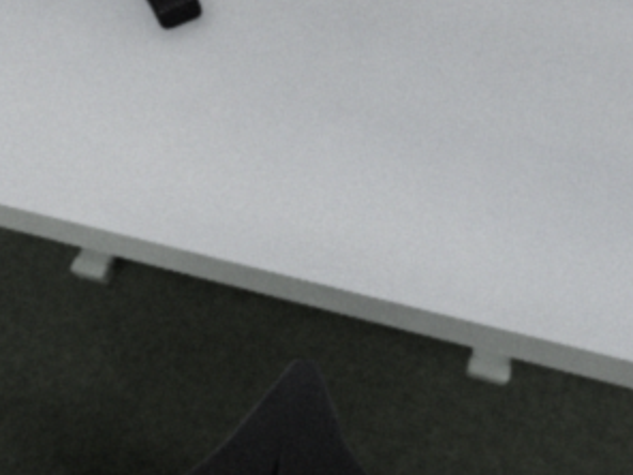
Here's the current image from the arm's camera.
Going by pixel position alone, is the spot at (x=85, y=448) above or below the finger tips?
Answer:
below
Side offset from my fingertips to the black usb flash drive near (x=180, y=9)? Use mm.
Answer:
left: 57 mm
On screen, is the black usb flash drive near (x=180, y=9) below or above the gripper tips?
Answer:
above
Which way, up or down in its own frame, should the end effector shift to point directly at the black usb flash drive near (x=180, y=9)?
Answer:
up
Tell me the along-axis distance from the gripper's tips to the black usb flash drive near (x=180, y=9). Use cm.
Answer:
15.4 cm
